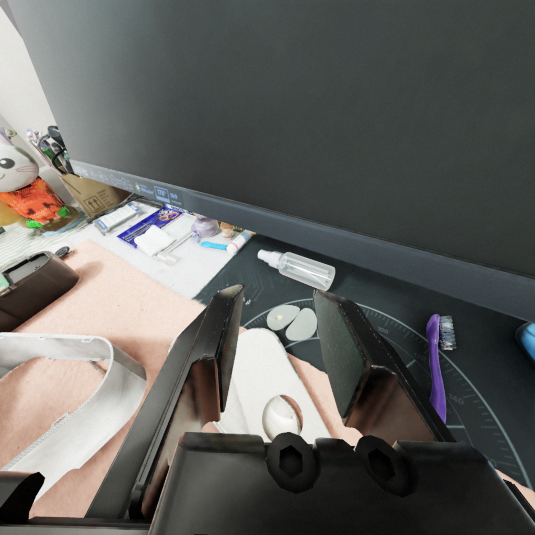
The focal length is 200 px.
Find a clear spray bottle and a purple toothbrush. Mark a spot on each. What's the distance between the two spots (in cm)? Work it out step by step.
Clear spray bottle: pixel (301, 272), depth: about 26.1 cm
Purple toothbrush: pixel (438, 403), depth: about 16.6 cm
Offset across the image: about 14.0 cm
Depth offset = 26.1 - 16.6 = 9.5 cm
Total distance = sqrt(offset across the image^2 + depth offset^2) = sqrt(14.0^2 + 9.5^2) = 16.9 cm
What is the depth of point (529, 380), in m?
0.18
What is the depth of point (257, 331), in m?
0.23
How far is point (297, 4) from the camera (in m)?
0.09
